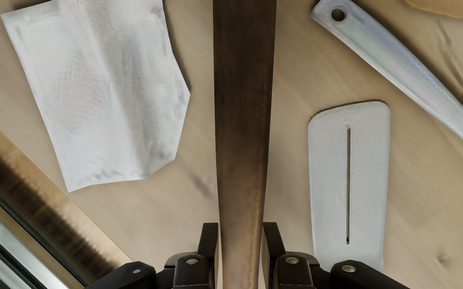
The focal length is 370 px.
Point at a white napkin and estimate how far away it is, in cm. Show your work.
Pixel: (131, 76)
Opposite edges: (37, 106), (177, 65)
Apparent span = sqrt((177 - 37)^2 + (106 - 65)^2) = 146 px
Actual span ≈ 11.1 cm
Depth = focal length * actual span / apparent span = 370 * 11.1 / 146 = 28.1 cm
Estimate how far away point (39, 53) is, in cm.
27.2
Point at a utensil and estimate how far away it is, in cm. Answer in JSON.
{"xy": [421, 86], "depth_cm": 26.9}
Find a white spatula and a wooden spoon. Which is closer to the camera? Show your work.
White spatula: pixel (366, 248), depth ≈ 30.6 cm
Wooden spoon: pixel (238, 20), depth ≈ 15.0 cm
Depths: 15.0 < 30.6
Closer to the camera: wooden spoon
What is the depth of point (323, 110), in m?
0.290
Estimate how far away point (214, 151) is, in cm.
29.4
